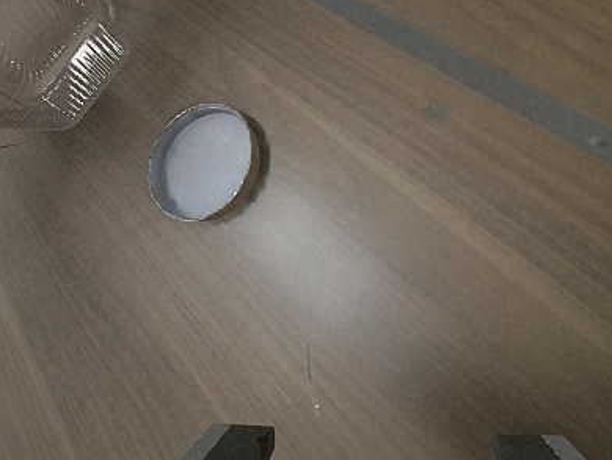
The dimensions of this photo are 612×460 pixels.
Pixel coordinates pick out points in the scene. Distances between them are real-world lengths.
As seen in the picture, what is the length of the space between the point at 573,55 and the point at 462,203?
104 mm

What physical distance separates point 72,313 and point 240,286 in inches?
5.75

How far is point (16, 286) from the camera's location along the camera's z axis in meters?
0.315

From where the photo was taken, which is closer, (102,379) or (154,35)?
(102,379)

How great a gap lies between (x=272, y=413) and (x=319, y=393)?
32 mm

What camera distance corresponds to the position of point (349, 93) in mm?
208

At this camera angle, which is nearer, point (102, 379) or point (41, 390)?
point (102, 379)

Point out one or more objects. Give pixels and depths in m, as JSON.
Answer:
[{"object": "jar lid", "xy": [190, 164], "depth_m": 0.253}]

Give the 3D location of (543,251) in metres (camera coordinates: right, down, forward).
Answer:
(0.124, 0.010, 0.153)

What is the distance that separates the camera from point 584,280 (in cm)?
14.4

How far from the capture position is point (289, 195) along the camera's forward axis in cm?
21.8

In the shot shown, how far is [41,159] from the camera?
328mm

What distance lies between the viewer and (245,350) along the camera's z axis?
218 mm

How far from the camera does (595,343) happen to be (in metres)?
0.141

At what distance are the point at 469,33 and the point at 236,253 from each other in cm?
20.7

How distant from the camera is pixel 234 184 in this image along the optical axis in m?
0.235

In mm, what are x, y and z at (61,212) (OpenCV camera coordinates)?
(-197, -19, 306)

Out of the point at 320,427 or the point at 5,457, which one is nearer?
the point at 320,427
